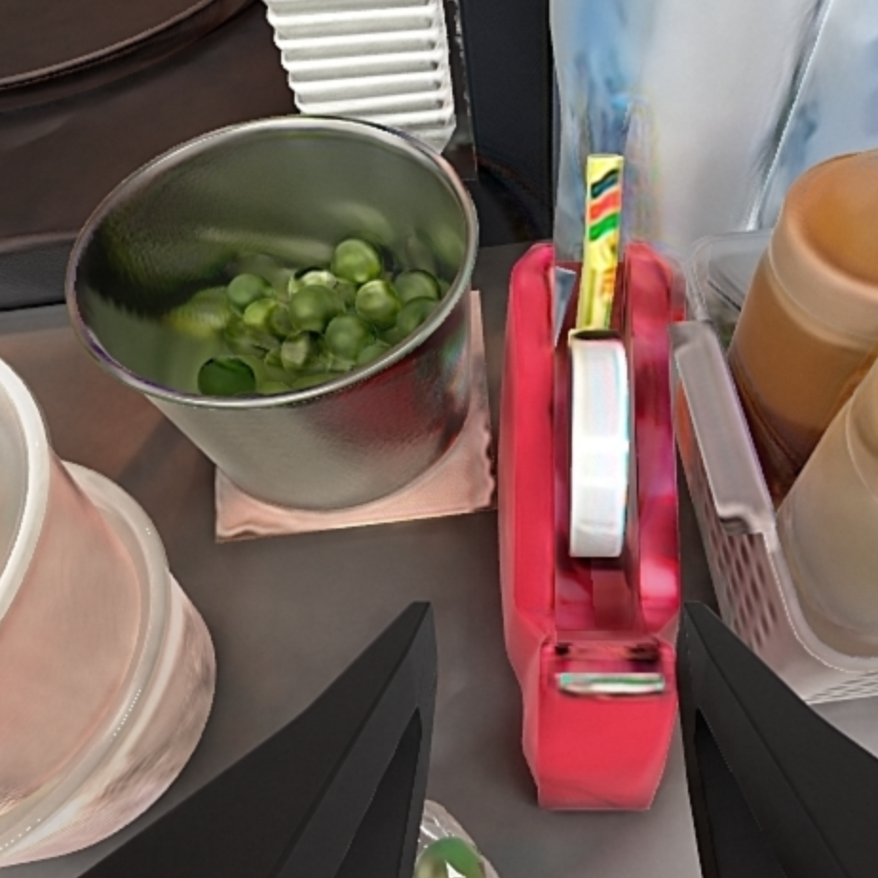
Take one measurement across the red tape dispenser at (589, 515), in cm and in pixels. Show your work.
Actual size ≈ 17.2 cm
Edges: (589, 328), (589, 809)
Size in pixels = 809 - 328 = 481 px
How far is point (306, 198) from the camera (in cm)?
36.1
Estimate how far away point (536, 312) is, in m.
0.28
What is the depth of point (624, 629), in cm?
28.1
